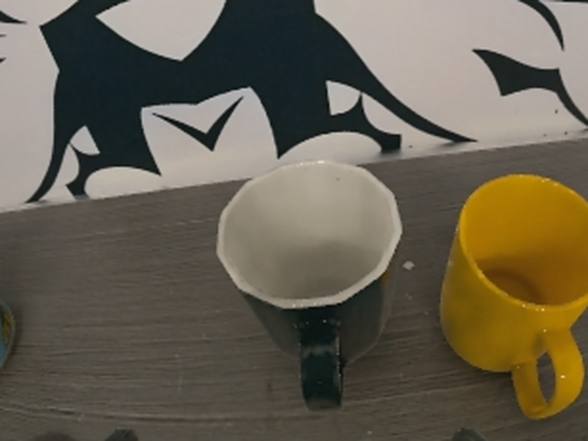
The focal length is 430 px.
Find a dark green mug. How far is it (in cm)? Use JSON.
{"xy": [307, 292], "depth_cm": 28.6}
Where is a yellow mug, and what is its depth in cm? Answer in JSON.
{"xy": [527, 273], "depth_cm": 26.0}
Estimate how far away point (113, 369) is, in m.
0.272
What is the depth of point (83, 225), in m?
0.374
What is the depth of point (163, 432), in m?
0.239
